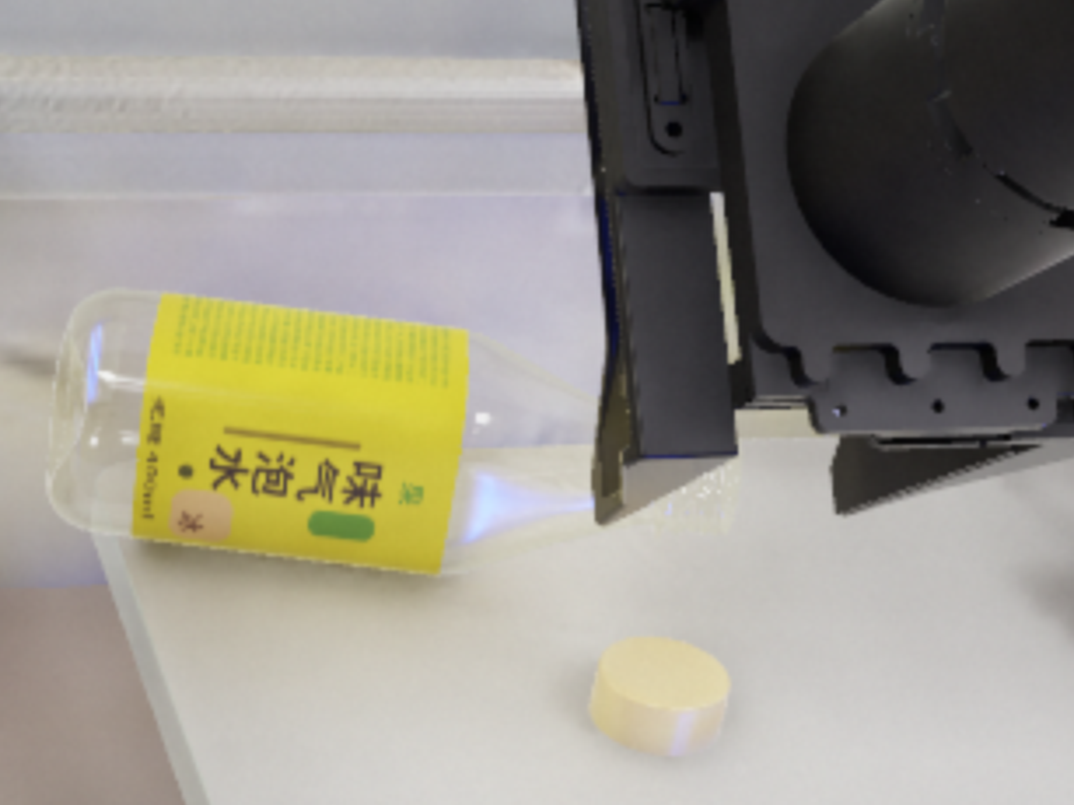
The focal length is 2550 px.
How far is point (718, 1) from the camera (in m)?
0.48
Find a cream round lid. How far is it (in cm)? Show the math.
Pixel: (683, 708)
Edge pixels: (594, 679), (723, 712)
Size in the image = sqrt((723 - 594)**2 + (712 - 679)**2) = 133 px
Real size ~ 3.1 cm
Depth = focal length * real size / size in the image = 2550 * 3.1 / 133 = 59.4 cm
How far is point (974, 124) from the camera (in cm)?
41.5
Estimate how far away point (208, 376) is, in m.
0.63
